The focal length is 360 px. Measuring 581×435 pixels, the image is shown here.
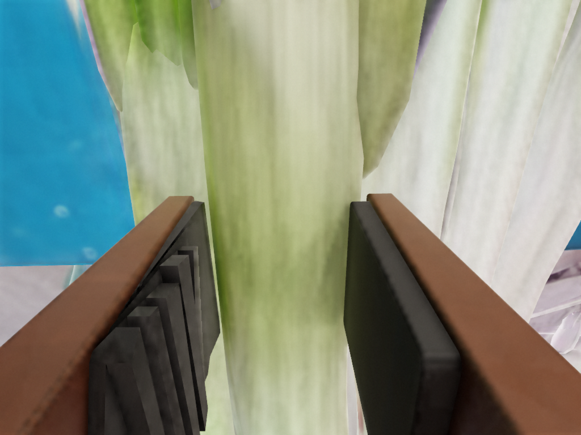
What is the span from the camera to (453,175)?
0.114 meters

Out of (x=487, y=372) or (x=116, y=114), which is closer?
(x=487, y=372)

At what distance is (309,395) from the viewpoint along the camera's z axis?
7.1 cm

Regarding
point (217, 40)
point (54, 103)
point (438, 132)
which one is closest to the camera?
point (217, 40)

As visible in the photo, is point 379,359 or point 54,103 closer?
point 379,359

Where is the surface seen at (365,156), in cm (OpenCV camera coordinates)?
(1.3, -1.0, 6.2)

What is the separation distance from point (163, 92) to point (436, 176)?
0.238 feet

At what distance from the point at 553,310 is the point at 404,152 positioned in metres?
0.413

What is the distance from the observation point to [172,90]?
0.293ft

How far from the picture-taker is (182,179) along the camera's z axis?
9.9 centimetres

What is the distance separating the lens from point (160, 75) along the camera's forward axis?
8.7 centimetres

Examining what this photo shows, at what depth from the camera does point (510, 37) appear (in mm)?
96

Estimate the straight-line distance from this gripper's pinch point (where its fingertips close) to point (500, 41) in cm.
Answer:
8.6

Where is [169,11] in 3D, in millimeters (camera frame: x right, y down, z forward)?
(-28, -48, 84)

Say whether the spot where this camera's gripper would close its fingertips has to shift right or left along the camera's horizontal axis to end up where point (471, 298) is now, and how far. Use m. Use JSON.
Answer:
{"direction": "right", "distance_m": 0.018}

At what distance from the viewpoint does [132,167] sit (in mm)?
97

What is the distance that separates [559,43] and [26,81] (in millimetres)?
237

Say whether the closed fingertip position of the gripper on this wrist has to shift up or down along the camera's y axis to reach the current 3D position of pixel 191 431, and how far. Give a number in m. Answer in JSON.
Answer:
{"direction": "down", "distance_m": 0.017}

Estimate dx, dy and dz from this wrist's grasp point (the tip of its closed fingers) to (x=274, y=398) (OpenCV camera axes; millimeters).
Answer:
(-1, 26, 4)

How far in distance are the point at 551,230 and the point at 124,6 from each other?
17.4 centimetres

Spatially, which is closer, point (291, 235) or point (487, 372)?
point (487, 372)

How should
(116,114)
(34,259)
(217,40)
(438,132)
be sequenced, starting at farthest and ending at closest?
(34,259)
(116,114)
(438,132)
(217,40)

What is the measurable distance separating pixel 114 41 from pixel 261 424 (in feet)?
0.296

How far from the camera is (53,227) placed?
22.9cm

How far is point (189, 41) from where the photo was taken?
0.085 m

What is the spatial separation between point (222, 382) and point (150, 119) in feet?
0.311

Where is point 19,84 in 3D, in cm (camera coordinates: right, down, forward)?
(-14.6, -7.2, 19.6)
